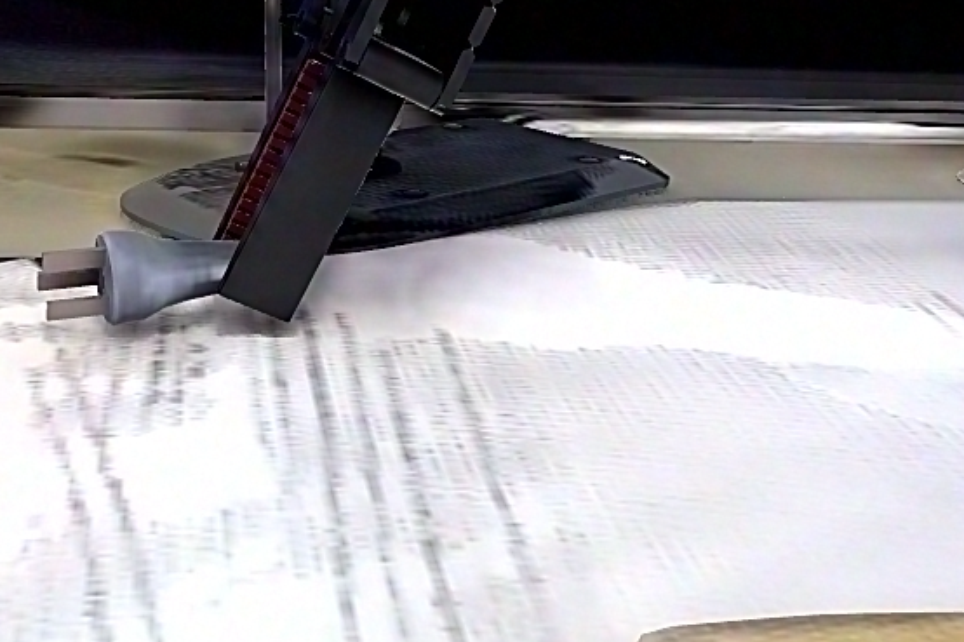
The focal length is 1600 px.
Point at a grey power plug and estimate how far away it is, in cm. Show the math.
Position in the image: (188, 267)
Edge pixels: (137, 231), (137, 321)
Span in the image = 321 - 231 = 90 px
Real span ≈ 2.6 cm
Distance from the camera = focal length · real span / span in the image = 1600 · 2.6 / 90 = 46.2 cm
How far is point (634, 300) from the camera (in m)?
0.52
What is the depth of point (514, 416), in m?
0.42
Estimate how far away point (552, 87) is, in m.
0.89
